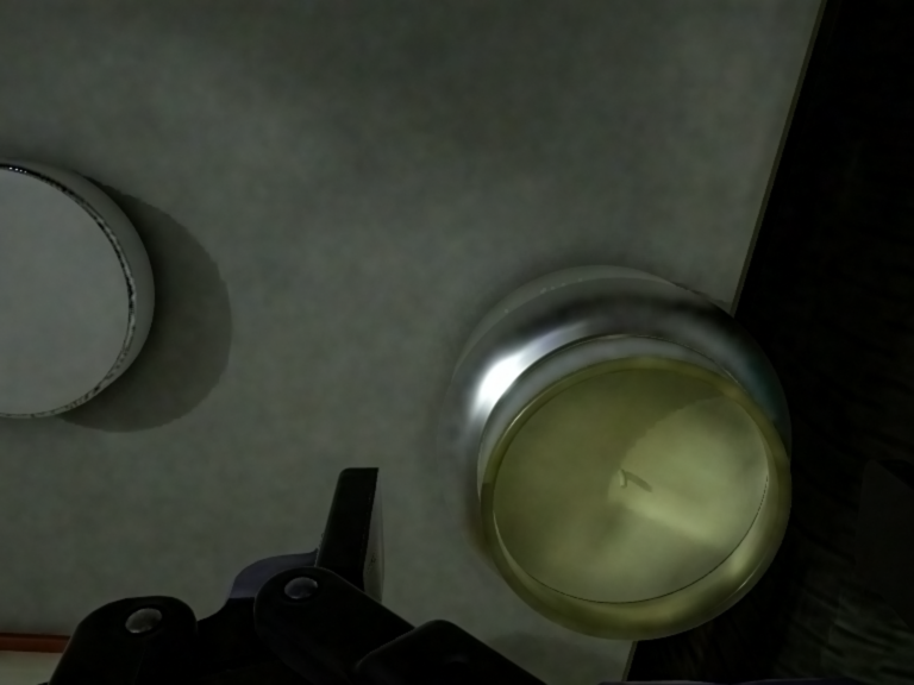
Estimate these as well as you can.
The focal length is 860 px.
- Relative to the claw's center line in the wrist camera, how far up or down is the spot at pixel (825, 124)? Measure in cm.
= up 6.0
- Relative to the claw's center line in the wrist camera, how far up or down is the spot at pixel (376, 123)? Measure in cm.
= up 6.6
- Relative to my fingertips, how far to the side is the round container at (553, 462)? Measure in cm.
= left 0.9
